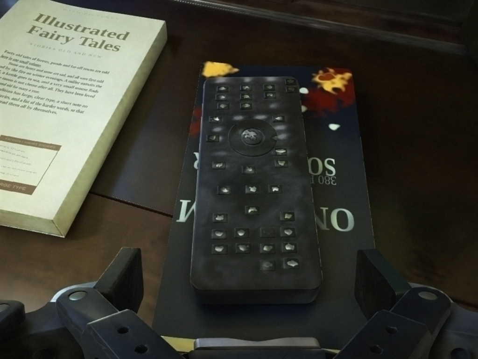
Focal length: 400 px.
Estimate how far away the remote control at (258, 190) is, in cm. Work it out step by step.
True size ≈ 5.8 cm
Endpoints: (196, 190), (311, 190)
Apparent size = 311 − 196 = 115 px
Distance from the camera = focal length × true size / apparent size = 400 × 5.8 / 115 = 20.2 cm
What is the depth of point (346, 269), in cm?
20.2
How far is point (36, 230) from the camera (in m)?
0.250
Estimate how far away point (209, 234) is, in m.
0.188
